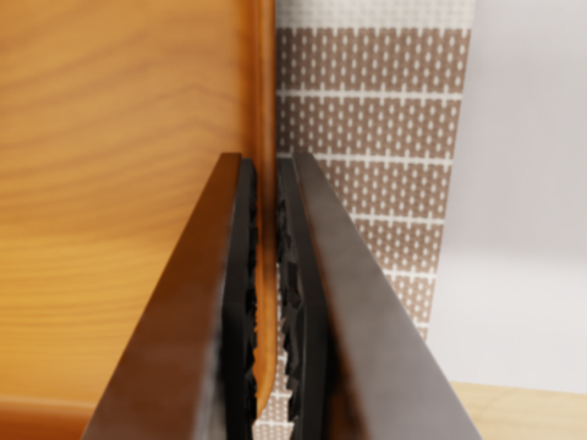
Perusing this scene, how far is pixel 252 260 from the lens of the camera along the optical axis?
0.176 feet

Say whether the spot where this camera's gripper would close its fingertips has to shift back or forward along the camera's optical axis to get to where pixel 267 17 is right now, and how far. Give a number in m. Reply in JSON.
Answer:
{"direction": "back", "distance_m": 0.017}

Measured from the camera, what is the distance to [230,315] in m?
0.042

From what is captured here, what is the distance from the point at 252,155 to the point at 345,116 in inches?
0.81

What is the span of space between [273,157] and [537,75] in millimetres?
54

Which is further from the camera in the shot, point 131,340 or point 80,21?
point 80,21

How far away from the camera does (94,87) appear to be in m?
0.093

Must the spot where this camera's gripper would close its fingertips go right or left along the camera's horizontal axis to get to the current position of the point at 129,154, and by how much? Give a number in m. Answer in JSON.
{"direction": "left", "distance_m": 0.030}

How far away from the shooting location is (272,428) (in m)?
0.130

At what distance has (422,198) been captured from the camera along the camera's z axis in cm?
9.8

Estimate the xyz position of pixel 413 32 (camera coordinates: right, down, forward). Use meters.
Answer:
(0.023, -0.036, 0.088)

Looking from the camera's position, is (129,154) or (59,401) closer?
(129,154)

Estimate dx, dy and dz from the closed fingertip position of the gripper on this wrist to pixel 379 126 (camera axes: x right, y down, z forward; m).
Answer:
(0.023, -0.017, 0.001)

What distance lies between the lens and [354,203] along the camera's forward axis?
0.329 feet

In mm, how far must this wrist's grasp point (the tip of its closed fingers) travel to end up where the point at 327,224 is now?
37

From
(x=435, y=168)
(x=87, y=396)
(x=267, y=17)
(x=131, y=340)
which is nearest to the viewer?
(x=131, y=340)

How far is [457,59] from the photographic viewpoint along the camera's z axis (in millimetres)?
89

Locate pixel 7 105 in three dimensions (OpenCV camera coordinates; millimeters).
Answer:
(-61, -24, 96)

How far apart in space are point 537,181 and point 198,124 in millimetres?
72

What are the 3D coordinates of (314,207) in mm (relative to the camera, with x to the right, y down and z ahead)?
(3, -2, 63)

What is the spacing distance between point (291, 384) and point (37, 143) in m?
0.078

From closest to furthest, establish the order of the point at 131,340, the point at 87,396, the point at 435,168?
the point at 131,340
the point at 435,168
the point at 87,396

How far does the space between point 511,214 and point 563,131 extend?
0.063ft

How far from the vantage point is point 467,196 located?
3.95 inches

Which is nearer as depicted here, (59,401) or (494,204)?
(494,204)

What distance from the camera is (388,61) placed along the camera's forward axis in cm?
9.0
